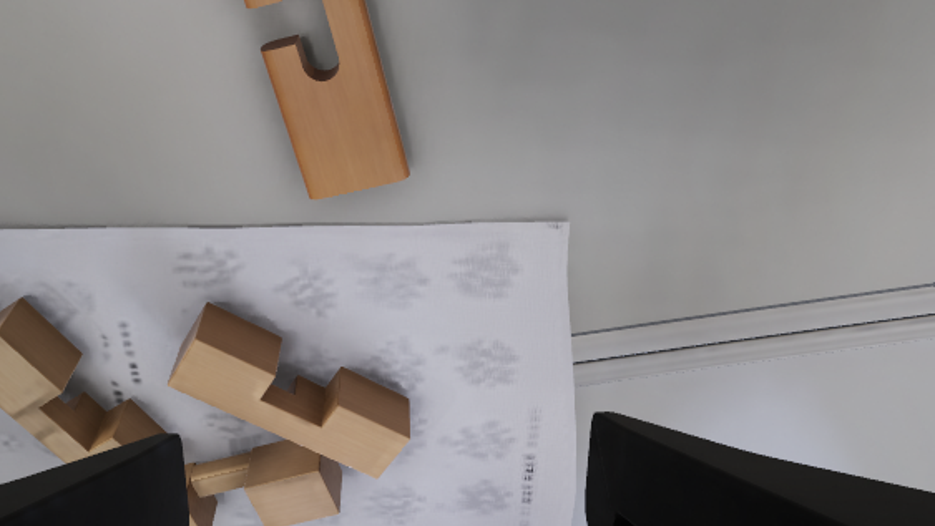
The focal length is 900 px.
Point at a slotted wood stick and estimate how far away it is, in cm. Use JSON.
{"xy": [352, 131], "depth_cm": 22.8}
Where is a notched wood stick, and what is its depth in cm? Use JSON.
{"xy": [359, 420], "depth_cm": 26.3}
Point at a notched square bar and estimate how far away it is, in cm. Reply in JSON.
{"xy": [27, 377], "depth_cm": 25.4}
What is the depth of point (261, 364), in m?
0.25
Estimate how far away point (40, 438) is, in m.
0.27
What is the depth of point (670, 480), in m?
0.08
